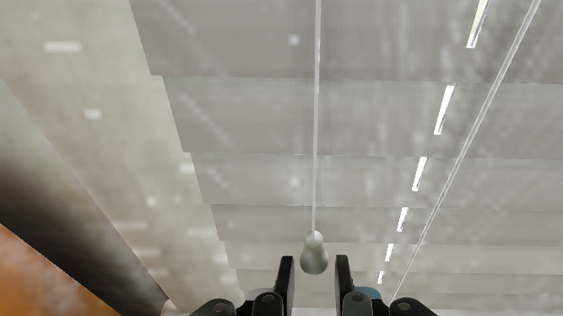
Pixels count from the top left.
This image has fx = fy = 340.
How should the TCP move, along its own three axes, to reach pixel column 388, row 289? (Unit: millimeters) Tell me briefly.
Shift 61 mm right, 69 mm down and 90 mm forward.

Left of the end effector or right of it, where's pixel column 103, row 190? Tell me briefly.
I'd say left.

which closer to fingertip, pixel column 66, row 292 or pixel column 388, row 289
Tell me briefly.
Pixel column 388, row 289 is the closer one.

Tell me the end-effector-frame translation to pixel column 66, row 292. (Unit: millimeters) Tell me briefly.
You'd move 299 mm left, 142 mm down and 198 mm forward.

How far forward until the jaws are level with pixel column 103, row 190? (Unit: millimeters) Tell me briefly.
That'd be 80 mm.

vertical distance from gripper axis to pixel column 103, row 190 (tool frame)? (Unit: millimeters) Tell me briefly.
That's 22 mm up, gripper frame.

